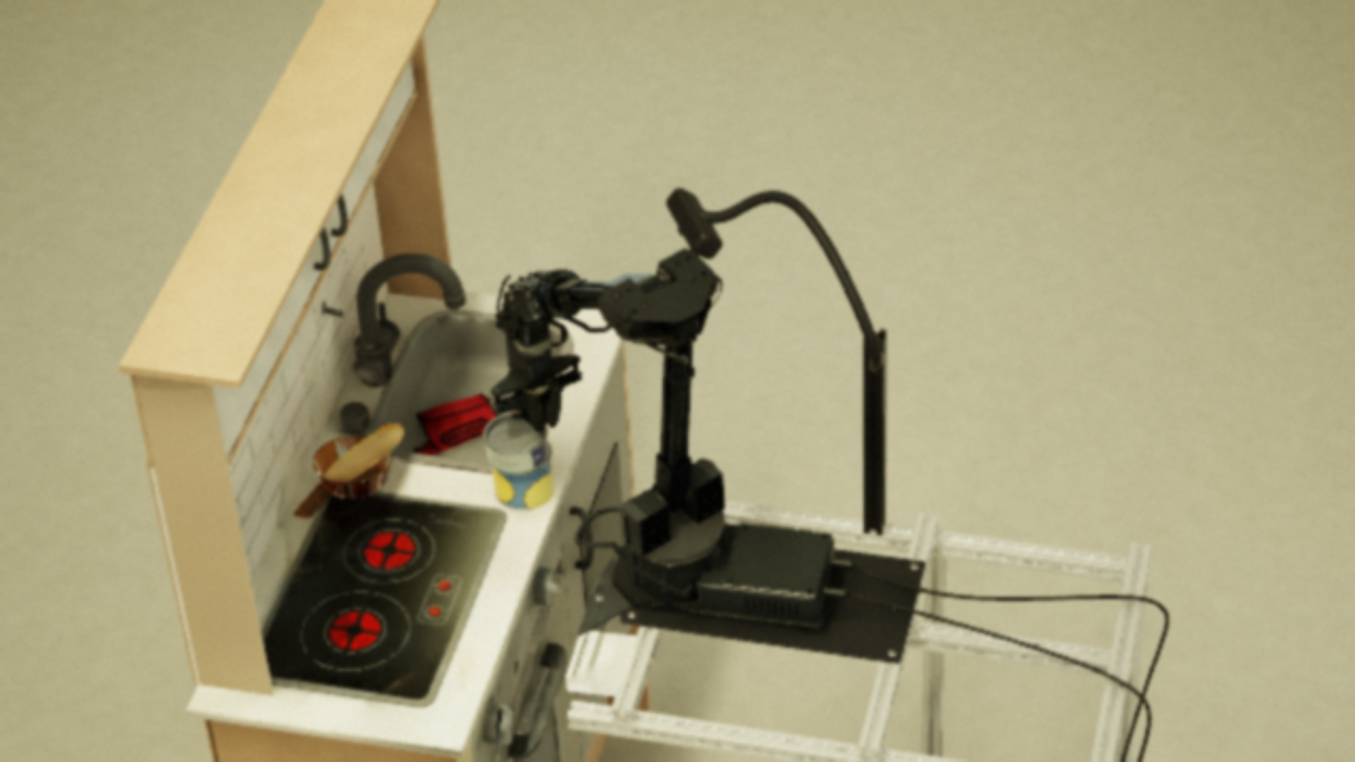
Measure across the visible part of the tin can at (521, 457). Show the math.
Actual size ≈ 6.0 cm
Edge pixels: (489, 462), (547, 454)
Size in the image = √((547 - 489)² + (462 - 454)²) = 59 px
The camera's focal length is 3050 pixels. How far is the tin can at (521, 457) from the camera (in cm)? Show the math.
Depth = focal length × actual size / size in the image = 3050 × 6.0 / 59 = 310.2 cm
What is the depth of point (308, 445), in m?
3.22
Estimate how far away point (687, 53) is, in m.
4.91
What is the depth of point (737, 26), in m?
4.96
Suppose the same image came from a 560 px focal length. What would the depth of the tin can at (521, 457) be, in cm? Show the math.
Depth = focal length × actual size / size in the image = 560 × 6.0 / 59 = 56.9 cm
